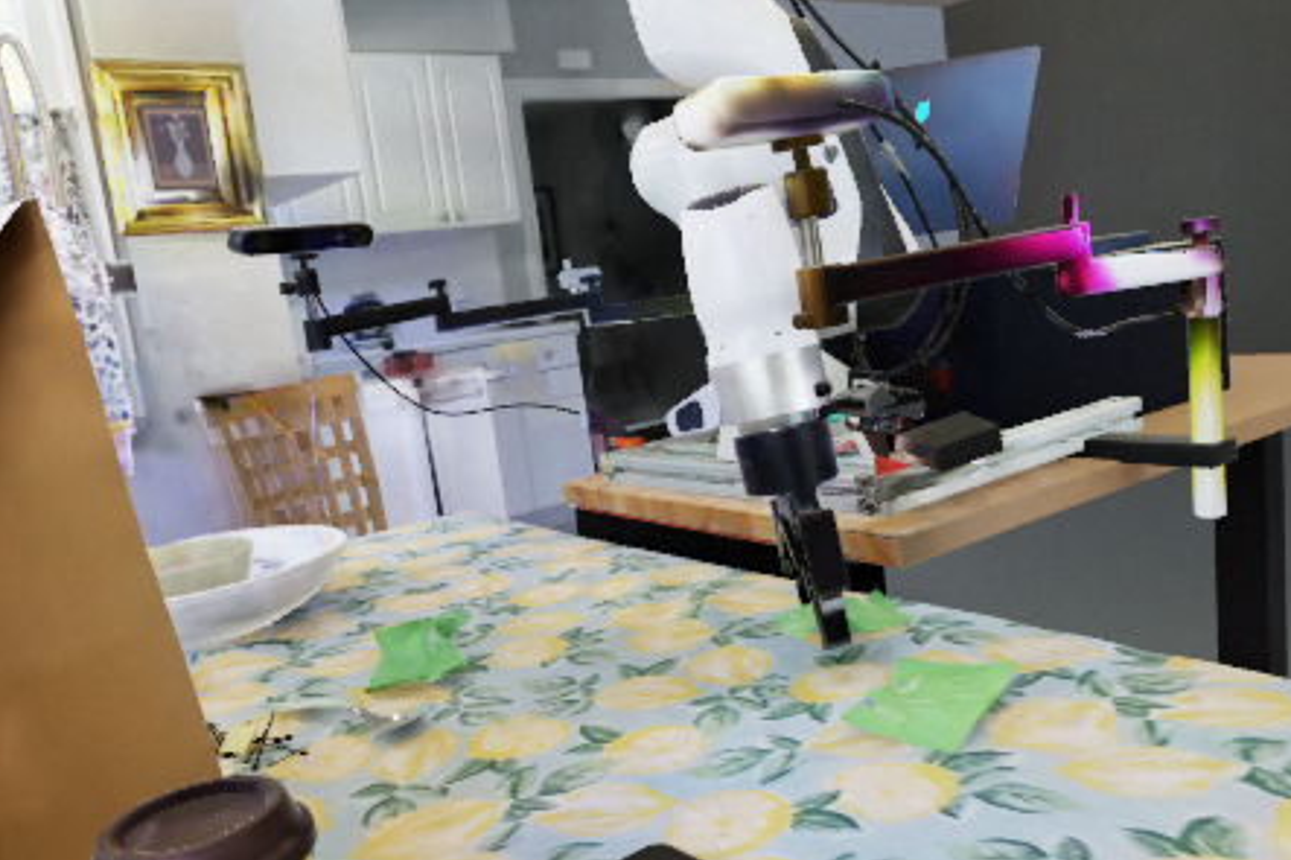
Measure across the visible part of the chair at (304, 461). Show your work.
Real size: about 27.3 cm
Edges: (227, 475), (369, 450)
Size in pixels = sqrt((369 - 227)^2 + (475 - 450)^2) = 144 px
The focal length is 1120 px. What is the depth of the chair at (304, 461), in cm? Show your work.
Distance = focal length * real size / size in pixels = 1120 * 27.3 / 144 = 212.3 cm
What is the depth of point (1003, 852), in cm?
56.8
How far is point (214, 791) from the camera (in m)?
0.448
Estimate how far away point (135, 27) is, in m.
2.000
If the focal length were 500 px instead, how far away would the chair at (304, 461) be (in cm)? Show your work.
Distance = focal length * real size / size in pixels = 500 * 27.3 / 144 = 94.8 cm
